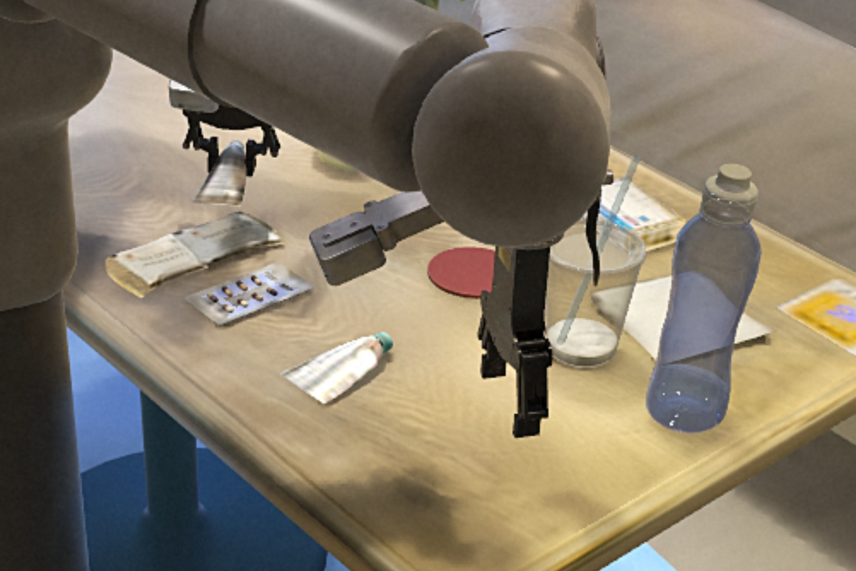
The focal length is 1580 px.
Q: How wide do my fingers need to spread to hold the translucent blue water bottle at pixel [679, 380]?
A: around 6 cm
